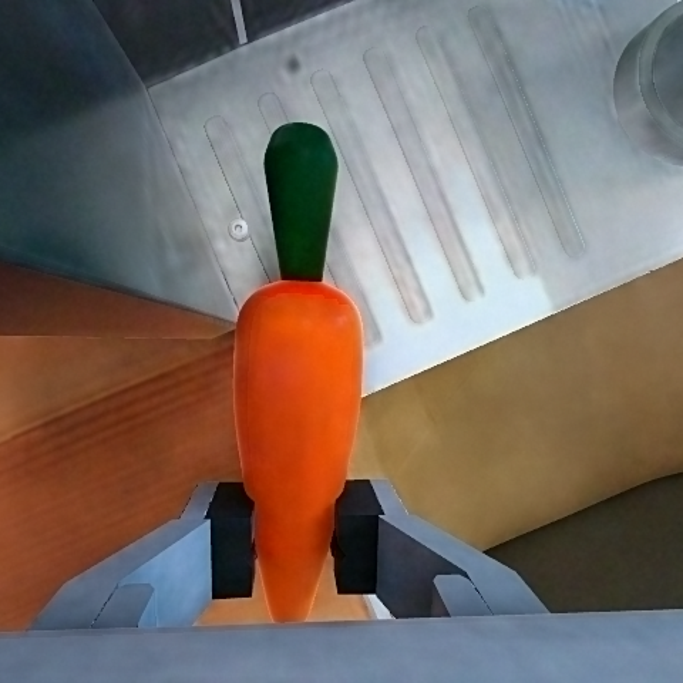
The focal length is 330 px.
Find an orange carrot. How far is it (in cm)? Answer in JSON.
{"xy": [306, 316], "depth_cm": 6.2}
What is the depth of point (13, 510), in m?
0.104
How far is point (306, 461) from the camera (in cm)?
6.6
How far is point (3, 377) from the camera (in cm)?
10.3
